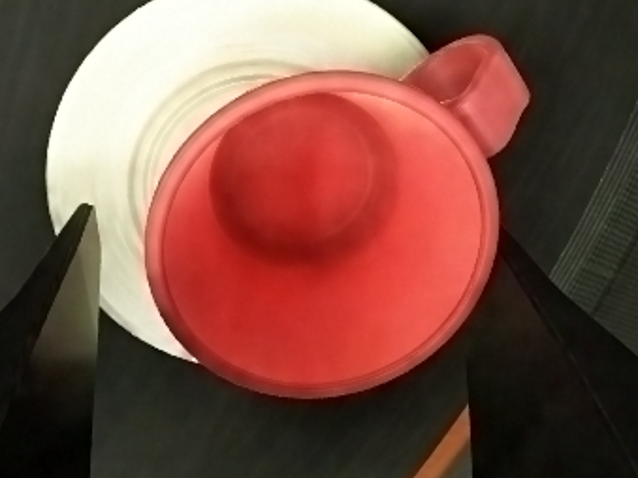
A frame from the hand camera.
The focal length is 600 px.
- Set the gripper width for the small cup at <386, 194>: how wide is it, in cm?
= 5.8
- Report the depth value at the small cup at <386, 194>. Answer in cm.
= 12.9
